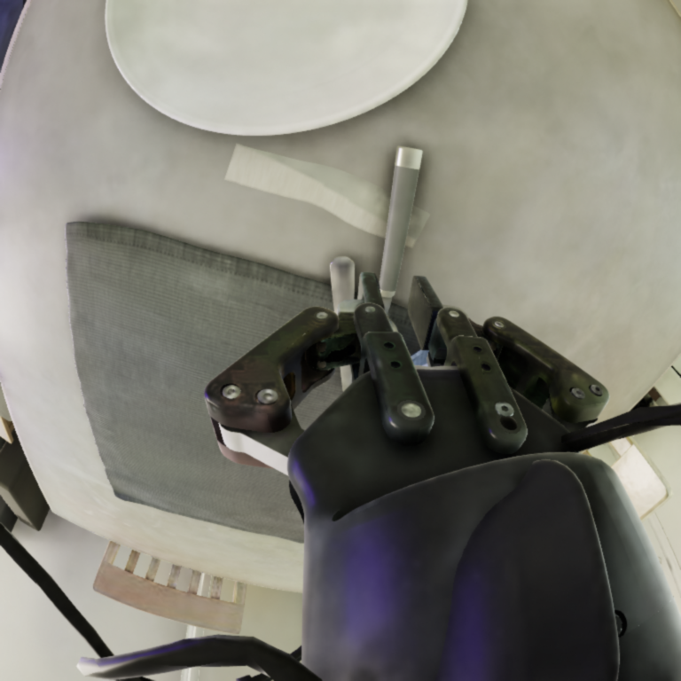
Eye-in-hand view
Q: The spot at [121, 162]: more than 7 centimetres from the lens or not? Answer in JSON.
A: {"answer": true}
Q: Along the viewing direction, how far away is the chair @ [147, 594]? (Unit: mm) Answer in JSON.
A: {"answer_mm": 604}
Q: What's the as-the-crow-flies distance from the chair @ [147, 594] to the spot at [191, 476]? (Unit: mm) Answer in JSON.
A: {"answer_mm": 657}
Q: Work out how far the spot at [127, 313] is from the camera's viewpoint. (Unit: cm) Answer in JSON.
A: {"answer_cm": 22.5}
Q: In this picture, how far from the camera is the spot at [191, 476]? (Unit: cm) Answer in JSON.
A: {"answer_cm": 35.7}
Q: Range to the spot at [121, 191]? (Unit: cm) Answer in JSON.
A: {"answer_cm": 17.5}
